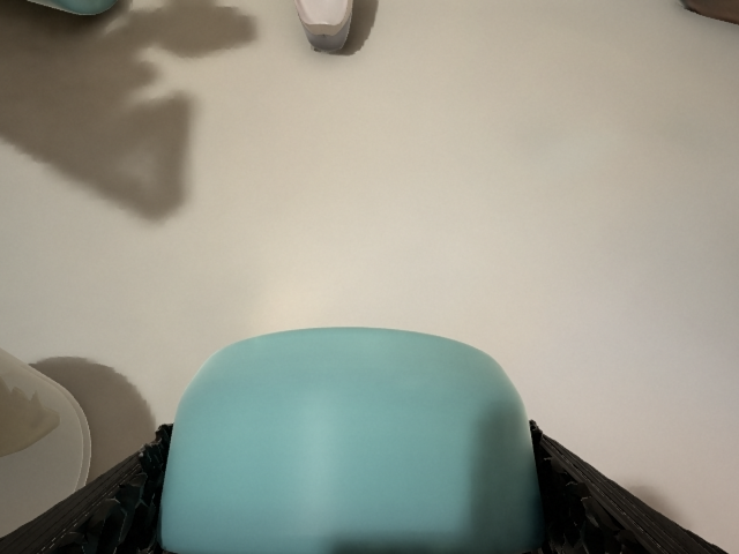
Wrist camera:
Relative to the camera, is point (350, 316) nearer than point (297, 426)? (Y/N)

N.

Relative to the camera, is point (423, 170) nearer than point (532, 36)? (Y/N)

Y.

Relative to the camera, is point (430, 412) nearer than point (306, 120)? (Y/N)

Y.

